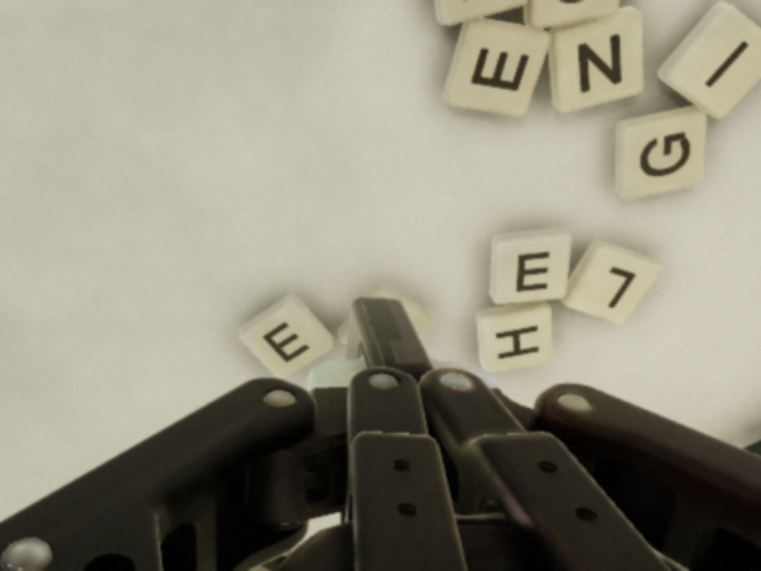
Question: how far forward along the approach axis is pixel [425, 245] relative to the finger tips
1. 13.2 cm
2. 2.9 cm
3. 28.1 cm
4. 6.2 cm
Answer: 2.

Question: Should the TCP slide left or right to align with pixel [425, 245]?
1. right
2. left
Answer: 1.

